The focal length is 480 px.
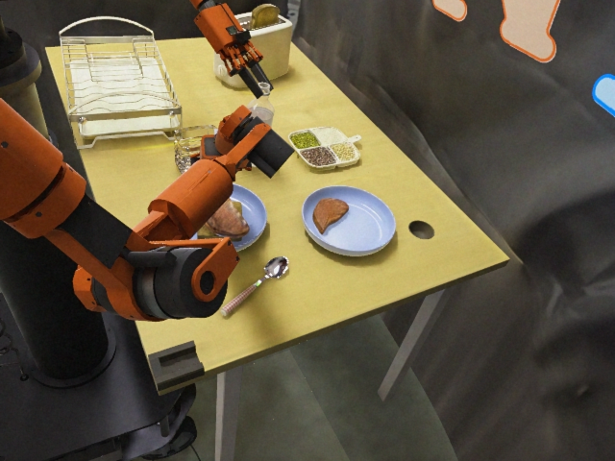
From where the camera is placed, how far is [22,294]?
0.863 metres

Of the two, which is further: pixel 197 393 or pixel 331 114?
pixel 197 393

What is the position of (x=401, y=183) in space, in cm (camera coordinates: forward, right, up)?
(123.7, 23.9, 11.9)

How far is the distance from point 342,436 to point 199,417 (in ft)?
1.460

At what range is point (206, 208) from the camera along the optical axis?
21.67 inches

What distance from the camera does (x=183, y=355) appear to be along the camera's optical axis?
2.640 ft

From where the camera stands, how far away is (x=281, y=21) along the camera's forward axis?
1.465 meters

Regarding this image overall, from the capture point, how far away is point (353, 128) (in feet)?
4.573

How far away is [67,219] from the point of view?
0.358 meters

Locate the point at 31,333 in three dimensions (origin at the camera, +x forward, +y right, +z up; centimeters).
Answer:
(95.5, -54.4, -20.3)

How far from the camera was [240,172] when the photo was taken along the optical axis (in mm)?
1176

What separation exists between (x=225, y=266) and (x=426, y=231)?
0.810m

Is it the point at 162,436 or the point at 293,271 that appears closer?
the point at 293,271

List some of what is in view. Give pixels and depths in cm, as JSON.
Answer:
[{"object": "metal wire basket", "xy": [182, 168], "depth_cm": 109.0}, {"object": "spoon", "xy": [280, 264], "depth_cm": 97.2}, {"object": "brown steak", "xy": [329, 206], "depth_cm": 109.9}, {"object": "blue plate", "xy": [372, 224], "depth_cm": 110.6}, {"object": "white divided dish", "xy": [353, 139], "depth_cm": 131.2}, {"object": "white dish rack", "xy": [72, 39], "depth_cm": 135.8}]

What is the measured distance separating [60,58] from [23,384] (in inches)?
36.73

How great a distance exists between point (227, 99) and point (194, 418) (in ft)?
3.157

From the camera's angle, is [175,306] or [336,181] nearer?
[175,306]

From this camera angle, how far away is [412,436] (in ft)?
5.041
